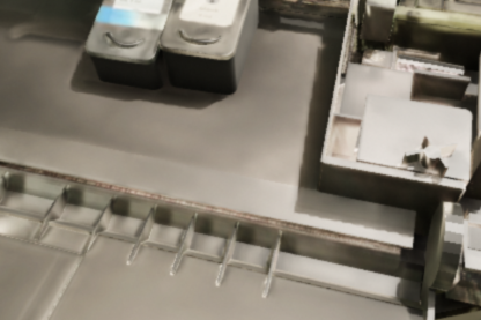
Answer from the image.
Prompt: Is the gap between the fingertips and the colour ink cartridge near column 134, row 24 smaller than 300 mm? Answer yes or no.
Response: yes

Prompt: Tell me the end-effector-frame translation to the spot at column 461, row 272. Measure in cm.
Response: In the gripper's own frame, the offset from the fingertips to the spot at column 461, row 272 is 9 cm right, 4 cm down and 10 cm forward.

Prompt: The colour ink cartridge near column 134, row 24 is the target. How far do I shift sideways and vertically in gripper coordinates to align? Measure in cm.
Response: Aligning the claw with the colour ink cartridge near column 134, row 24 in the end effector's frame takes 3 cm left and 4 cm up.

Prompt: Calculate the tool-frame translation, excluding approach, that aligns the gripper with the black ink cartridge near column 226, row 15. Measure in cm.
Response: Move the gripper 1 cm right and 4 cm up.

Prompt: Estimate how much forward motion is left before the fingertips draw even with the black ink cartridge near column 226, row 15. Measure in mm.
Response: Close to 166 mm.

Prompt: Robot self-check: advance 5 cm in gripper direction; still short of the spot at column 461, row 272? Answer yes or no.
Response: yes

